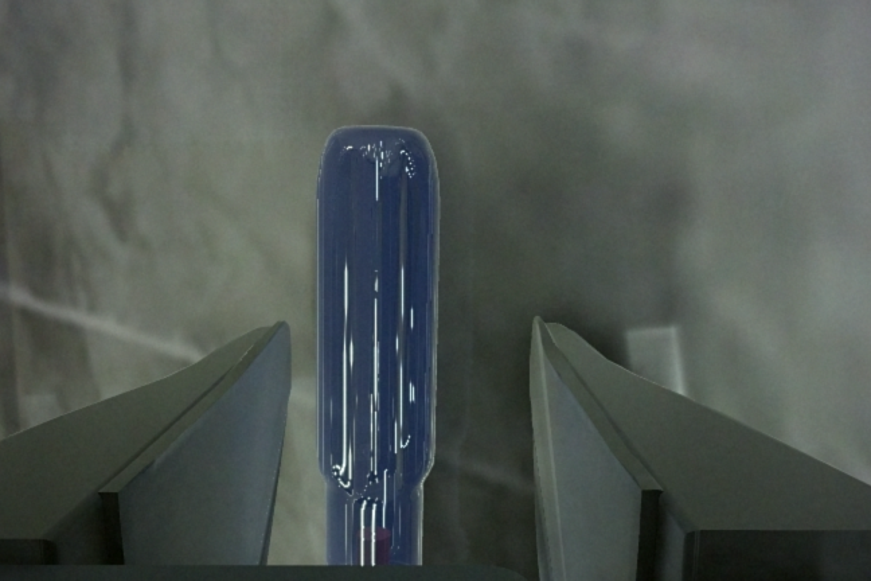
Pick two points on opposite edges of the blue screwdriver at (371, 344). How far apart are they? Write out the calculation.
True size: about 1.9 cm
Opposite edges: (316, 344), (436, 344)
Size in the image = 436 - 316 = 120 px
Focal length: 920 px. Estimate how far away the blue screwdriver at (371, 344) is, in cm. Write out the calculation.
Depth = focal length * true size / size in the image = 920 * 1.9 / 120 = 14.6 cm
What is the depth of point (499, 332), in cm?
15.5
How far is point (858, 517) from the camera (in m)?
0.076
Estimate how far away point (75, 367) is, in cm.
18.7
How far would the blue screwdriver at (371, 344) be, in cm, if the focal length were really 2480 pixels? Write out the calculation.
Depth = focal length * true size / size in the image = 2480 * 1.9 / 120 = 39.3 cm
